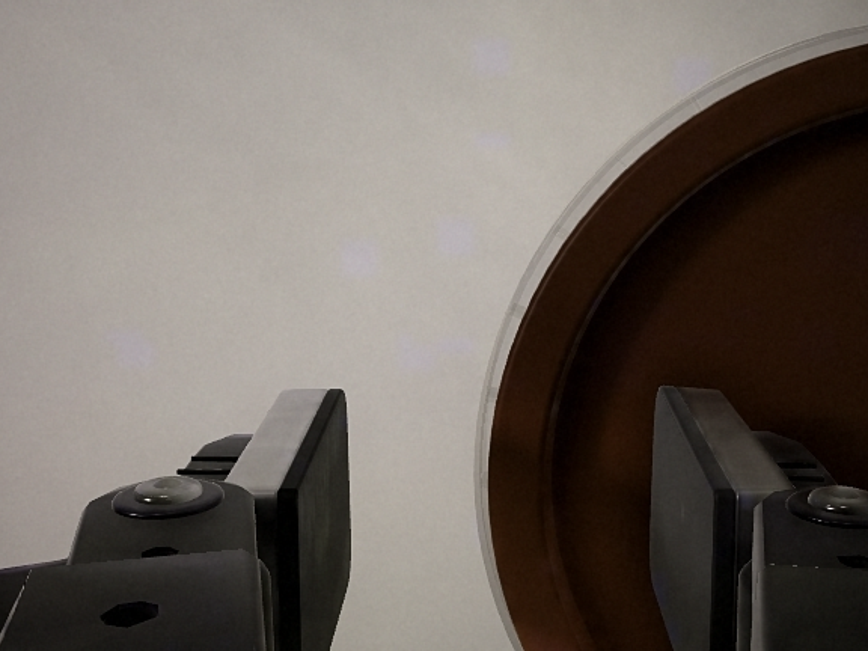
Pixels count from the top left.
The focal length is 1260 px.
1. What would it take, sideways and vertically, for the arm to point at point <445, 109>? Answer in cm. Digits only. Count right and down as positive.
[-0.8, -3.4]
2. What would it take, sideways and vertically, for the arm to point at point <35, 543>? Answer in cm. Digits only. Positive means right and down.
[-10.6, 6.7]
3. Is point <128, 428> left or right of the gripper, and by how much? Answer in cm. Digits only. Count right as positive.
-8.2
